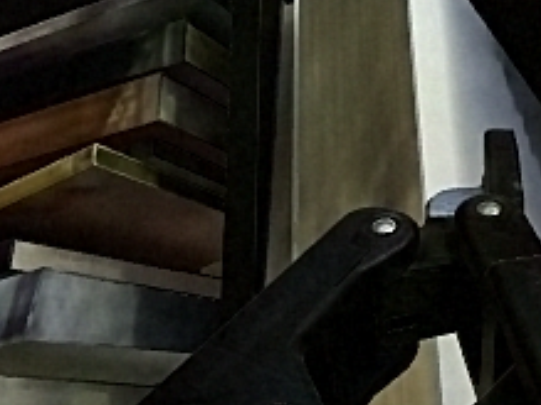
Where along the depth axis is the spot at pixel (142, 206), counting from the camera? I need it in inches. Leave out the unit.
17.4
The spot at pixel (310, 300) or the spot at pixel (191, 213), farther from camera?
spot at pixel (191, 213)
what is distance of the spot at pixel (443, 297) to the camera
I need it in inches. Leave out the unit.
4.8
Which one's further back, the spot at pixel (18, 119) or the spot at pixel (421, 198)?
spot at pixel (18, 119)
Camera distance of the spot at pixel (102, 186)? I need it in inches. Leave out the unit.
16.2
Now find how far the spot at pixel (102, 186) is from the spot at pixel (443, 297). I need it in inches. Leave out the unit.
12.3
